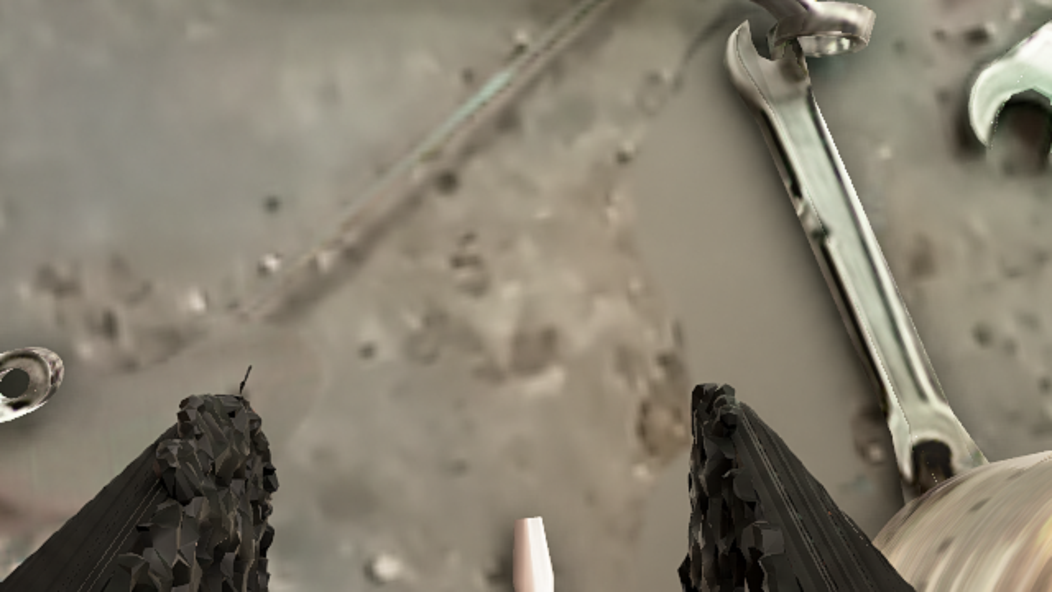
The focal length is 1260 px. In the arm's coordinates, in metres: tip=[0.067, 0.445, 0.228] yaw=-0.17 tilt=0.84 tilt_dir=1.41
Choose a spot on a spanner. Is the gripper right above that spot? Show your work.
Spanner: at (822, 204)
Where the gripper would land: (517, 485)
Gap right in the picture: about 0.081 m
Gap up in the picture: about 0.074 m
Picture right, in the arm's axes = (cos(yaw), sin(yaw)) = (cos(-0.17), sin(-0.17)) = (0.986, -0.169)
Picture up, in the arm's axes = (-sin(yaw), cos(yaw)) = (0.169, 0.986)
Move = gap right * picture right + gap up * picture up = 0.081 * (0.986, -0.169) + 0.074 * (0.169, 0.986) = (0.092, 0.059) m
New position = tip + move = (0.067, 0.445) + (0.092, 0.059) = (0.159, 0.504) m
Length of the move = sqrt(0.092^2 + 0.059^2) = 0.109 m
Lined up (within 0.02 m)? 0.109 >= 0.02, so no
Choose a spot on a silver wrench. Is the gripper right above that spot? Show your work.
Silver wrench: at (38, 370)
Where the gripper would land: (517, 485)
Gap right in the picture: about -0.122 m
Gap up in the picture: about 0.030 m
Picture right, in the arm's axes = (cos(yaw), sin(yaw)) = (cos(-0.17), sin(-0.17)) = (0.986, -0.169)
Picture up, in the arm's axes = (-sin(yaw), cos(yaw)) = (0.169, 0.986)
Move = gap right * picture right + gap up * picture up = -0.122 * (0.986, -0.169) + 0.030 * (0.169, 0.986) = (-0.115, 0.050) m
New position = tip + move = (0.067, 0.445) + (-0.115, 0.050) = (-0.048, 0.495) m
Length of the move = sqrt((-0.115)^2 + 0.050^2) = 0.125 m
Lined up (within 0.02 m)? 0.125 >= 0.02, so no
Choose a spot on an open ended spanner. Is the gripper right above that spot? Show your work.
Open ended spanner: at (1026, 69)
Where the gripper would land: (517, 485)
Gap right in the picture: about 0.137 m
Gap up in the picture: about 0.111 m
Picture right, in the arm's axes = (cos(yaw), sin(yaw)) = (cos(-0.17), sin(-0.17)) = (0.986, -0.169)
Picture up, in the arm's axes = (-sin(yaw), cos(yaw)) = (0.169, 0.986)
Move = gap right * picture right + gap up * picture up = 0.137 * (0.986, -0.169) + 0.111 * (0.169, 0.986) = (0.154, 0.086) m
New position = tip + move = (0.067, 0.445) + (0.154, 0.086) = (0.221, 0.531) m
Length of the move = sqrt(0.154^2 + 0.086^2) = 0.176 m
Lined up (within 0.02 m)? 0.176 >= 0.02, so no
